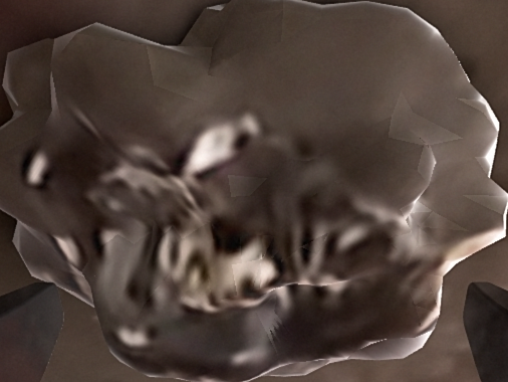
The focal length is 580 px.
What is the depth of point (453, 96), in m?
0.12
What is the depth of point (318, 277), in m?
0.11
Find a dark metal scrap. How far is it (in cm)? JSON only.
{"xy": [269, 143], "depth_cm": 10.8}
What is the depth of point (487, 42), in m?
0.11
